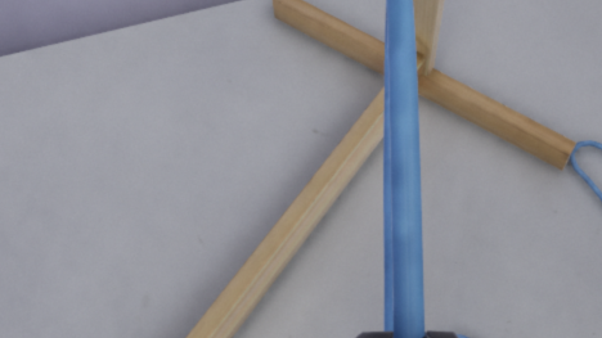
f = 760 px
Can you tell how far the spot at column 555, row 117 is from the camera (cm)? Tell me briefly. Answer: Roughly 58.6 centimetres.
Where along the depth axis is the spot at column 552, row 44, counting from the camera (cm)? Tell me briefly. Answer: It's roughly 62.1 centimetres from the lens.
Depth of the spot at column 237, row 172 from the viewer (cm)? Tell me briefly. Answer: It's roughly 58.1 centimetres from the lens.
What's the depth to the spot at column 200, row 195 (cm)? Tell me briefly. Answer: It's about 57.4 centimetres away.
What distance is the spot at column 81, row 130 from the camera at (cm)? Tell me briefly. Answer: Roughly 60.8 centimetres from the viewpoint.
In this image, is the spot at column 214, row 111 over 50 centimetres away from the camera? Return a boolean. Answer: true
